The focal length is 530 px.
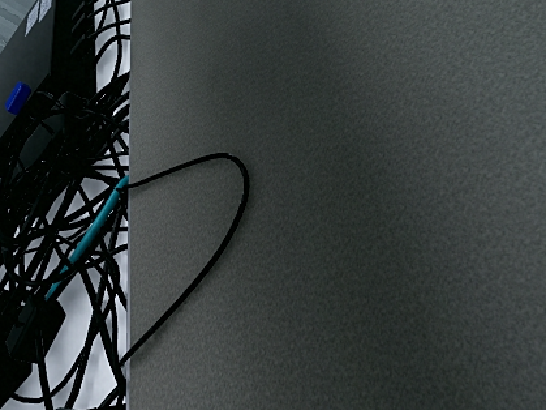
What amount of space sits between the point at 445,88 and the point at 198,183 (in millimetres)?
182

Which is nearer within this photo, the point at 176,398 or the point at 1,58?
the point at 176,398

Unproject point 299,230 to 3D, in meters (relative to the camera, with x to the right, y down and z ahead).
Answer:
(0.014, 0.013, 0.286)

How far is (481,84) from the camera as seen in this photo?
240 millimetres

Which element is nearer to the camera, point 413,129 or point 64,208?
point 413,129

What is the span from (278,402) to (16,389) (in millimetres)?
315

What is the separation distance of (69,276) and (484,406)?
0.33 m

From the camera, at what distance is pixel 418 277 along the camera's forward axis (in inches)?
9.01

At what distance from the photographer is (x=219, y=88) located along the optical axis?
1.296 feet

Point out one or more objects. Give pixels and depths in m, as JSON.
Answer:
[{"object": "electronic equipment", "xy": [37, 145], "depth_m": 0.542}]

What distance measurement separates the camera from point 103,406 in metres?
0.35

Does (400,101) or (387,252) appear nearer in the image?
(387,252)

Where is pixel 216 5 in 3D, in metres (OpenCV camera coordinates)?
(-0.049, -0.175, 0.448)

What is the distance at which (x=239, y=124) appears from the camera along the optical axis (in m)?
0.36

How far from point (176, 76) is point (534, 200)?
12.86 inches

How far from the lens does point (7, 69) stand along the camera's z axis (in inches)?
28.27

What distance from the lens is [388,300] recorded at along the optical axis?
23.5 cm

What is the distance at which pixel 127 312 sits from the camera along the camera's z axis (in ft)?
1.24
